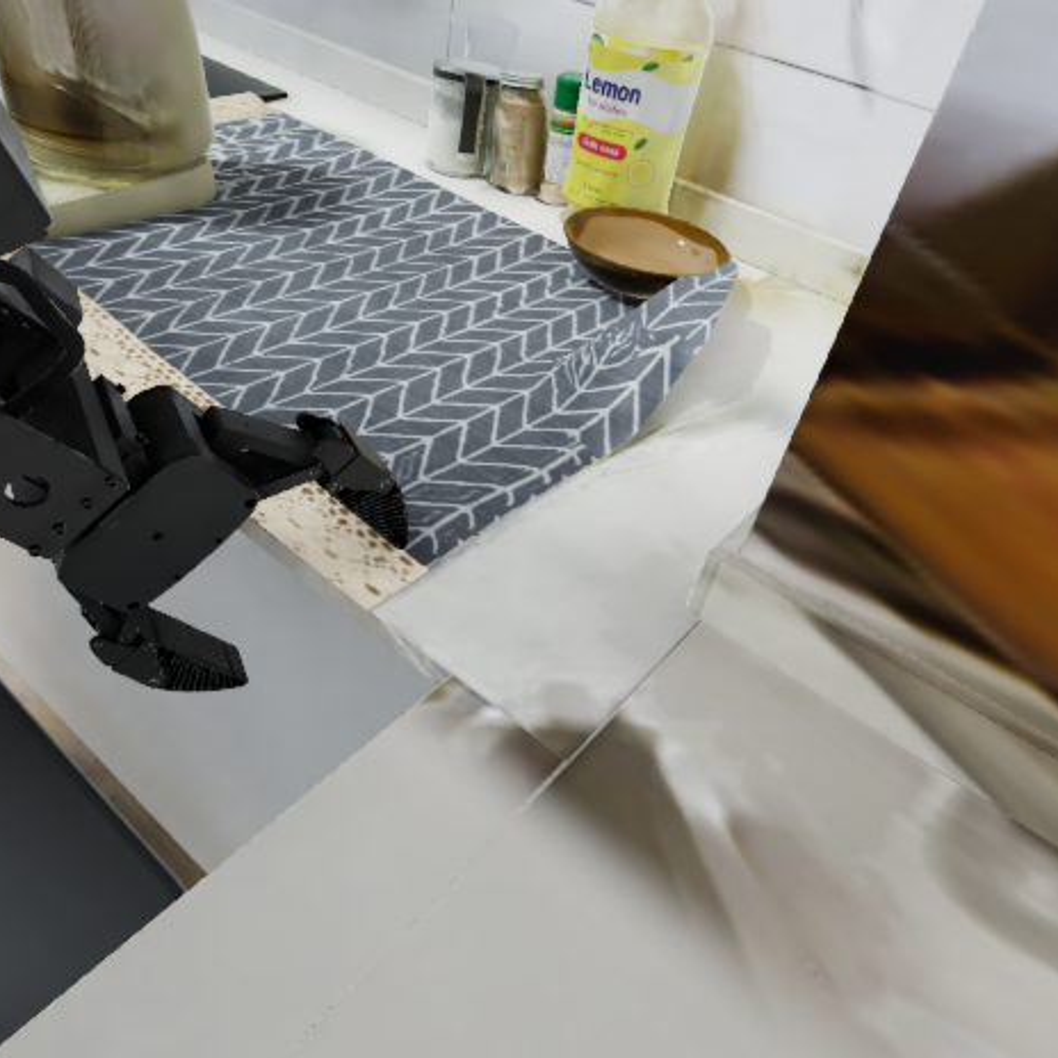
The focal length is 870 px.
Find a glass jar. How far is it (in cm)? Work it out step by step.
Pixel: (461, 140)
Edge pixels: (454, 175), (467, 71)
Size in pixels = sqrt((467 - 454)**2 + (175 - 71)**2) = 105 px
True size ~ 9.4 cm
Distance from the camera = focal length * true size / size in pixels = 870 * 9.4 / 105 = 77.9 cm
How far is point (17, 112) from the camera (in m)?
0.653
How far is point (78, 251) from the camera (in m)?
0.646
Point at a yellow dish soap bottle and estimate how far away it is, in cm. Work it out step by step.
Pixel: (650, 106)
Edge pixels: (579, 95), (690, 114)
Size in pixels = sqrt((690 - 579)**2 + (114 - 95)**2) = 113 px
True size ~ 9.5 cm
Distance from the camera = focal length * true size / size in pixels = 870 * 9.5 / 113 = 73.1 cm
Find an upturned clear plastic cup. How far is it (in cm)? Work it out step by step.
Pixel: (477, 37)
Edge pixels: (442, 40), (514, 51)
Size in pixels = sqrt((514 - 442)**2 + (51 - 40)**2) = 73 px
True size ~ 6.7 cm
Distance from the camera = focal length * true size / size in pixels = 870 * 6.7 / 73 = 79.8 cm
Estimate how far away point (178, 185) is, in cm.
70.4
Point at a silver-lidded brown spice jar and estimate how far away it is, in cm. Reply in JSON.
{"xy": [525, 178], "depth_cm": 82.8}
